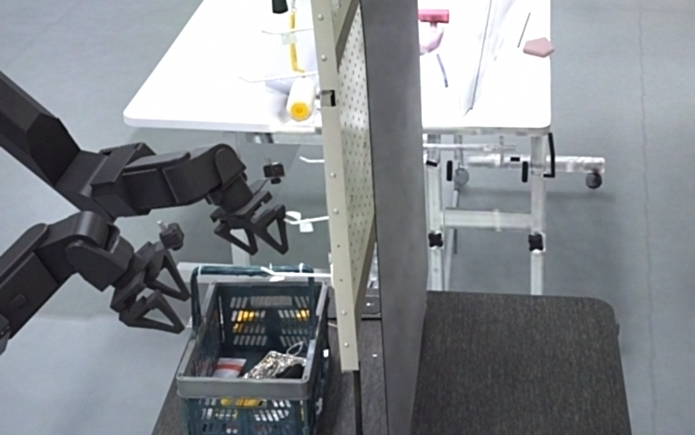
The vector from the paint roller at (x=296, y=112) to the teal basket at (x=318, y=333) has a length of 0.37 m.
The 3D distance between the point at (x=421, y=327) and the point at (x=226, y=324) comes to 0.34 m.
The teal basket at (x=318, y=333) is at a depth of 2.02 m.
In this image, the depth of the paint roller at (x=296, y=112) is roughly 1.89 m.
